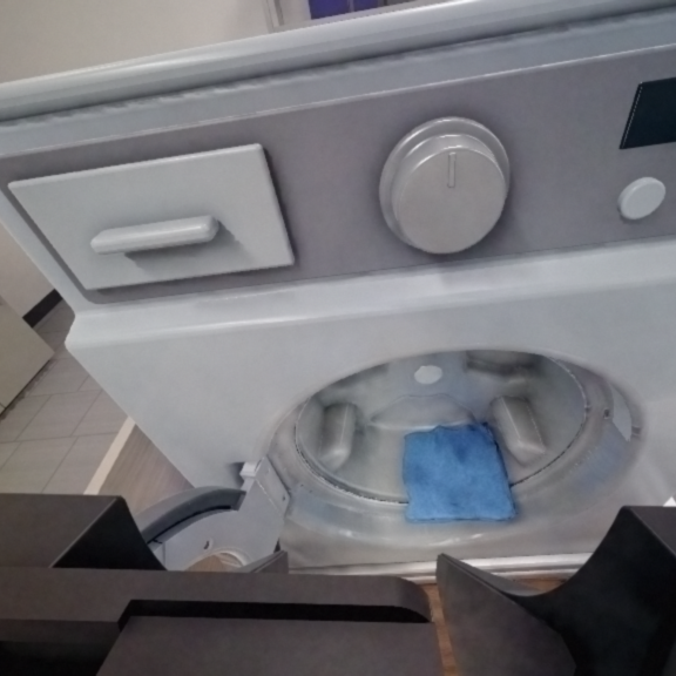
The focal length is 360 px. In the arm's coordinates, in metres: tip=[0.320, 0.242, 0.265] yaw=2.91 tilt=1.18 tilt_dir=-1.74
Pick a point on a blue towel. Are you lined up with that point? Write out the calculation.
Blue towel: at (448, 461)
Spot straight below the gripper: (405, 672)
Gap right in the picture ≈ 0.062 m
Gap up in the picture ≈ 0.148 m
Picture right, in the arm's axes = (cos(yaw), sin(yaw)) = (cos(2.91), sin(2.91)) = (-0.973, 0.230)
Picture up, in the arm's axes = (-sin(yaw), cos(yaw)) = (-0.230, -0.973)
Move = gap right · picture right + gap up · picture up = 0.062 · (-0.973, 0.230) + 0.148 · (-0.230, -0.973) = (-0.094, -0.130) m
Target = tip + move = (0.320, 0.242) + (-0.094, -0.130) = (0.226, 0.112) m
Length of the move = √((-0.094)² + (-0.130)²) = 0.160 m
Lined up (within 0.02 m)? 0.160 ≥ 0.02, so no
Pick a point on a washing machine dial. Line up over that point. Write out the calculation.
Washing machine dial: at (448, 205)
Spot straight below the gripper: (405, 672)
Gap right in the picture ≈ 0.044 m
Gap up in the picture ≈ 0.080 m
Picture right, in the arm's axes = (cos(yaw), sin(yaw)) = (cos(2.91), sin(2.91)) = (-0.973, 0.230)
Picture up, in the arm's axes = (-sin(yaw), cos(yaw)) = (-0.230, -0.973)
Move = gap right · picture right + gap up · picture up = 0.044 · (-0.973, 0.230) + 0.080 · (-0.230, -0.973) = (-0.061, -0.068) m
Target = tip + move = (0.320, 0.242) + (-0.061, -0.068) = (0.259, 0.174) m
Length of the move = √((-0.061)² + (-0.068)²) = 0.091 m
Lined up before the move (within 0.02 m)? 0.091 ≥ 0.02, so no
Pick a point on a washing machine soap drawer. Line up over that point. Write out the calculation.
Washing machine soap drawer: at (235, 211)
Spot straight below the gripper: (405, 672)
Gap right in the picture ≈ -0.039 m
Gap up in the picture ≈ 0.092 m
Picture right, in the arm's axes = (cos(yaw), sin(yaw)) = (cos(2.91), sin(2.91)) = (-0.973, 0.230)
Picture up, in the arm's axes = (-sin(yaw), cos(yaw)) = (-0.230, -0.973)
Move = gap right · picture right + gap up · picture up = -0.039 · (-0.973, 0.230) + 0.092 · (-0.230, -0.973) = (0.017, -0.098) m
Target = tip + move = (0.320, 0.242) + (0.017, -0.098) = (0.337, 0.144) m
Length of the move = √(0.017² + (-0.098)²) = 0.099 m
Lined up before the move (within 0.02 m)? 0.099 ≥ 0.02, so no
